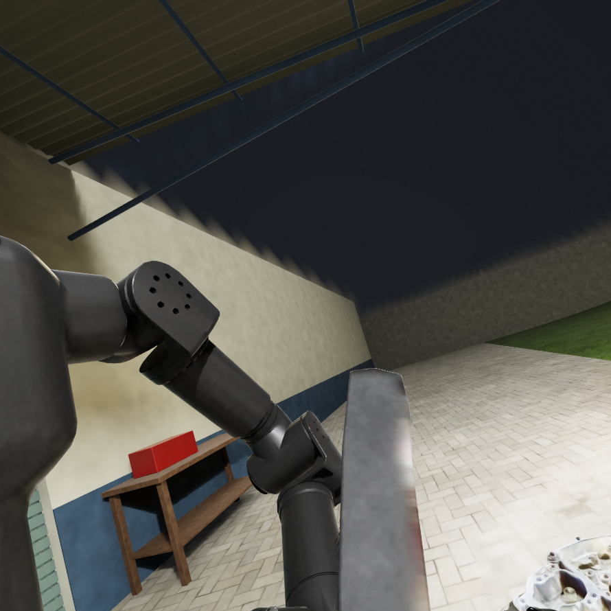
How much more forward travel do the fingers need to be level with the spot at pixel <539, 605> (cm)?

About 27.8 cm.

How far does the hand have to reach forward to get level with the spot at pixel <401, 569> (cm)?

About 1.6 cm along the axis.

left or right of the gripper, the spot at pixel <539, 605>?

Confirmed: right.

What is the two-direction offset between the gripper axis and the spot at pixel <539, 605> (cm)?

You'd move 20.0 cm to the right and 25.5 cm down.

